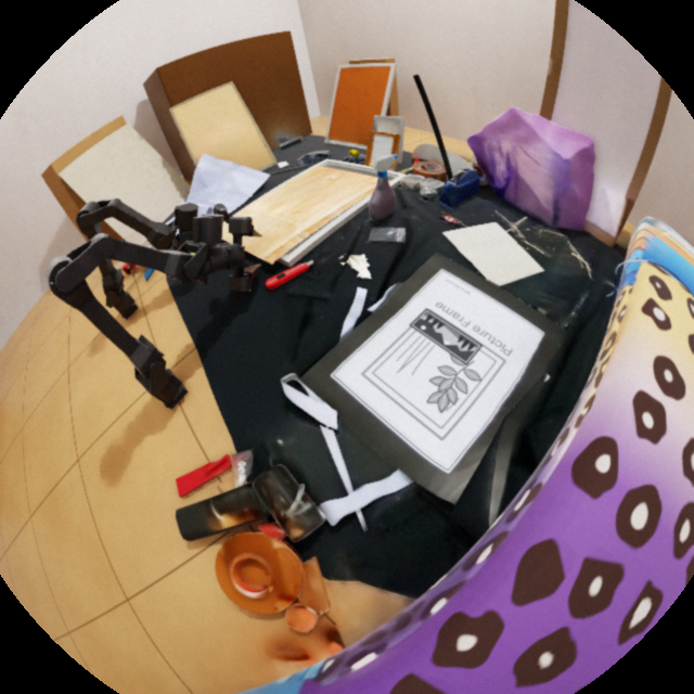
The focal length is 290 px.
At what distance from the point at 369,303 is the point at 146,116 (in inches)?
73.94

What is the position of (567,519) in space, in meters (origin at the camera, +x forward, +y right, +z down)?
(0.206, 0.241, 0.189)

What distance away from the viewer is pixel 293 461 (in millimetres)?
486

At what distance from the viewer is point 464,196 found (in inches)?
32.96

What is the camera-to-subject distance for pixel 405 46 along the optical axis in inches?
36.52

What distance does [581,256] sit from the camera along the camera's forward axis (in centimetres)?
66.2

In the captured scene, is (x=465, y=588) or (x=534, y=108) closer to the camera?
(x=465, y=588)

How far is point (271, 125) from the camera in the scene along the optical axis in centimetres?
128.6

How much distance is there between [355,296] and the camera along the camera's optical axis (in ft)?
2.204

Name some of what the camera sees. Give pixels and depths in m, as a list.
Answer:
- dark sheet [565, 283]: 0.614 m
- round orange-brown disc [255, 588]: 0.336 m
- pale wooden board [323, 187]: 0.961 m
- purple plastic bag [532, 168]: 0.648 m
- red flat strip [207, 471]: 0.478 m
- dark elongated container [195, 521]: 0.394 m

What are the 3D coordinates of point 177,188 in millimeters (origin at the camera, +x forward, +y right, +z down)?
(1168, -900, -843)

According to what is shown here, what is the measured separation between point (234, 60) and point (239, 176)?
0.742 metres

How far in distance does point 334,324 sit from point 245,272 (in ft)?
0.874

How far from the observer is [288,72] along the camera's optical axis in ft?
3.581

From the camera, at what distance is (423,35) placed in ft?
2.649

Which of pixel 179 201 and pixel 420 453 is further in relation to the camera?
pixel 179 201

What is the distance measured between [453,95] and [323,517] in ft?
5.974

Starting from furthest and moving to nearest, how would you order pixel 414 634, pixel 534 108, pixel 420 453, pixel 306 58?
pixel 306 58 → pixel 534 108 → pixel 420 453 → pixel 414 634
